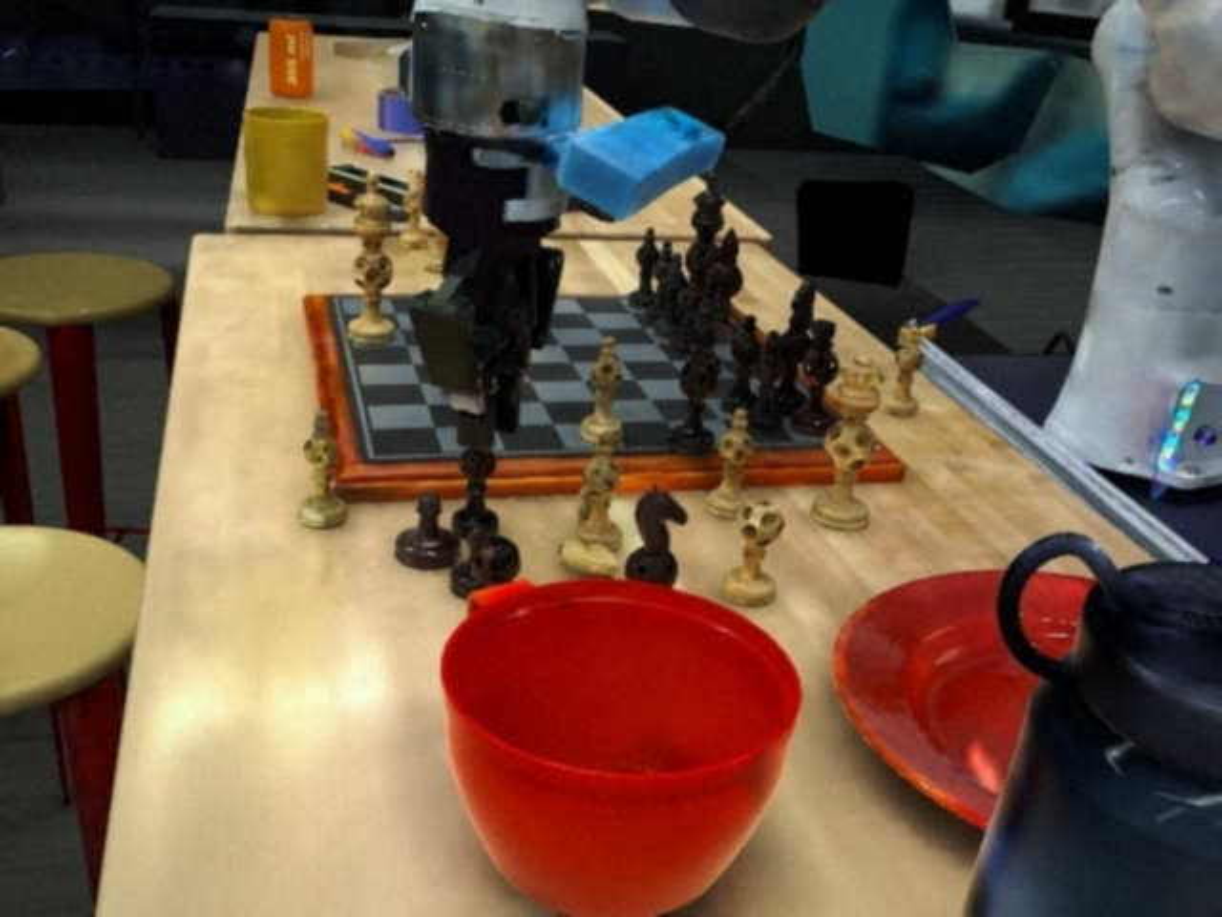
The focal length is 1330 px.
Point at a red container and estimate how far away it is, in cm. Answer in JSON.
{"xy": [629, 768], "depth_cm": 58.2}
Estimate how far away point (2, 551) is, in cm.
133.8
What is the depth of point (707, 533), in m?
0.80
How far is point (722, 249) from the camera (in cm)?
105.5
